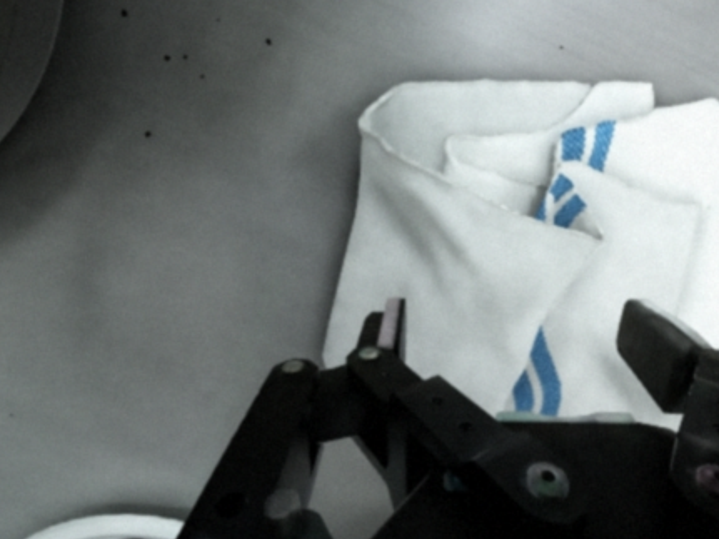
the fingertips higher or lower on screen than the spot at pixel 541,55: lower
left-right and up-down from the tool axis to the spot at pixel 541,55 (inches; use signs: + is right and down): (+0.8, -3.9)
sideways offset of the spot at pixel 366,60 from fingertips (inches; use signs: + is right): -2.3
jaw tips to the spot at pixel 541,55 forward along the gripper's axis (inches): 2.5
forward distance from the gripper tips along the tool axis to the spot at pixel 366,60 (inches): 2.5
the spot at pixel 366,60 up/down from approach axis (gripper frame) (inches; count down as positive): -3.8
